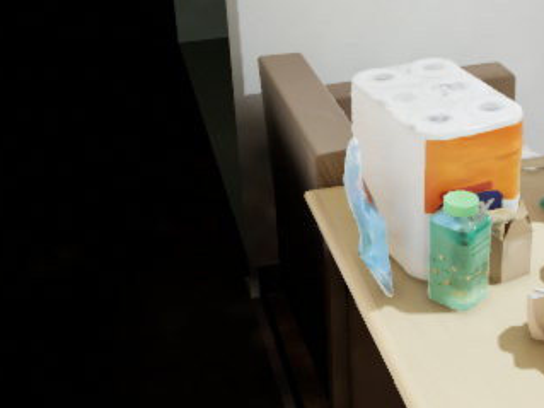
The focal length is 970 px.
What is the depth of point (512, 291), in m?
1.692
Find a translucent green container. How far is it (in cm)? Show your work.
Position in the image: (456, 263)
Opposite edges: (428, 257), (489, 260)
Size in the image = sqrt((489 - 428)^2 + (260 - 257)^2) = 61 px
Physical size ≈ 10.2 cm
Depth = focal length * physical size / size in the image = 970 * 10.2 / 61 = 162.2 cm
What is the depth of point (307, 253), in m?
2.375
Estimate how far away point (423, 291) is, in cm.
170.5
